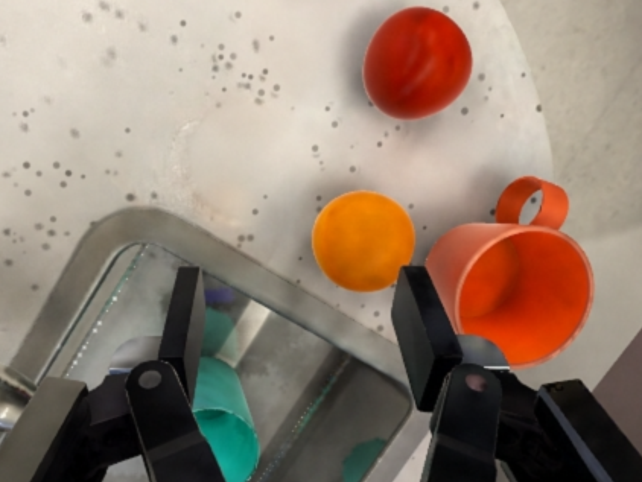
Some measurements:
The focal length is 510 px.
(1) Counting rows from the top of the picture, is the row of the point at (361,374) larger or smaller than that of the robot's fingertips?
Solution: larger
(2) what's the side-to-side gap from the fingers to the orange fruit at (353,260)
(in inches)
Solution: right by 1
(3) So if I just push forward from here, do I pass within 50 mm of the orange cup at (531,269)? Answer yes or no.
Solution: no
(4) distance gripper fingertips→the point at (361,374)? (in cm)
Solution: 15
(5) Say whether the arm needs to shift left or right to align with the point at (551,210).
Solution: right
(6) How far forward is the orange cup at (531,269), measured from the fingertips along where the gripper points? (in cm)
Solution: 5
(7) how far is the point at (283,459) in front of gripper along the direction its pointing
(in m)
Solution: 0.05
